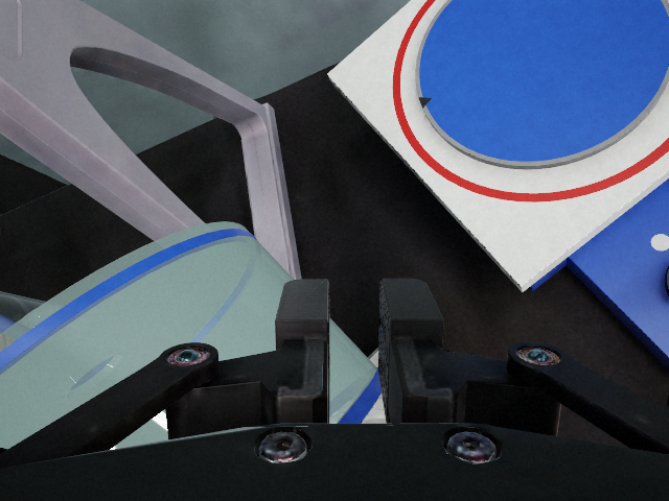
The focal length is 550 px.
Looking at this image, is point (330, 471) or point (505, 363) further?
point (505, 363)

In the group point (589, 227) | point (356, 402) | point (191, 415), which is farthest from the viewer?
point (589, 227)

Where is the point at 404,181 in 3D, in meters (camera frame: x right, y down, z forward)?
(0.046, -0.046, 0.366)

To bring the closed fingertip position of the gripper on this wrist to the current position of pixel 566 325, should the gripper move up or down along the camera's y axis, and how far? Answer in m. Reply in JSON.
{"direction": "down", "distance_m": 0.028}

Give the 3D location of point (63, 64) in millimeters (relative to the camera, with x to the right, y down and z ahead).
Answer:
(-104, -71, 210)

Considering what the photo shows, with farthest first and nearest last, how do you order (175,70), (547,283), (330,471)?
(547,283)
(175,70)
(330,471)

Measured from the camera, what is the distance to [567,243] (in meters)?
0.224

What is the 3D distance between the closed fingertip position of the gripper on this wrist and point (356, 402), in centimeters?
5.2

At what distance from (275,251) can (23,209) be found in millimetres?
273

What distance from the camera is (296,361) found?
0.074 meters

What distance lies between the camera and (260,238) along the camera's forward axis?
0.374m

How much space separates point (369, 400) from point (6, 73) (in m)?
0.158

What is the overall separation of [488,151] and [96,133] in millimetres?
164

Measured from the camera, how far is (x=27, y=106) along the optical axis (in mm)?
190

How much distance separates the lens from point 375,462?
44mm

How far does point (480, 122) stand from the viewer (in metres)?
0.248

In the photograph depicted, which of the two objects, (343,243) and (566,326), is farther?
(343,243)

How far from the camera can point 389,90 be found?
27.4 cm

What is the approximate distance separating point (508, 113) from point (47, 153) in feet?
0.628

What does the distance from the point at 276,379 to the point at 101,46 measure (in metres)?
0.217

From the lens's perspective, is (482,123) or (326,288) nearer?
(326,288)

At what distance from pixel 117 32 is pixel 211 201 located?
18.0cm

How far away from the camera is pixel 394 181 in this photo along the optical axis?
0.369m

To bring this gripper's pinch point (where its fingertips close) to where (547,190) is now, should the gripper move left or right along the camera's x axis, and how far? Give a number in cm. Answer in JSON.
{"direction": "right", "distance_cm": 8.6}

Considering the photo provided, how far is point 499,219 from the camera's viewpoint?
23.6cm

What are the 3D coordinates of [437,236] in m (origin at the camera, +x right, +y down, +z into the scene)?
(0.065, -0.009, 0.348)

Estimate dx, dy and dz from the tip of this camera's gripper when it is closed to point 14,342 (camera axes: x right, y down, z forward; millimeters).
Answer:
(-72, 6, 18)
